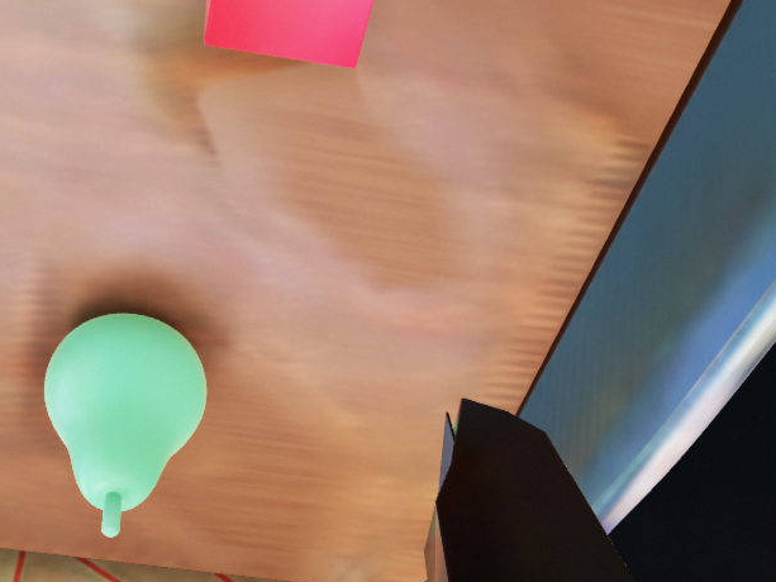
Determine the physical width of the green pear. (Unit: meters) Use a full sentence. In reality, the green pear is 0.038 meters wide.
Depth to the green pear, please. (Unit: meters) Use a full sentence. The distance between the camera and the green pear comes out to 0.293 meters.
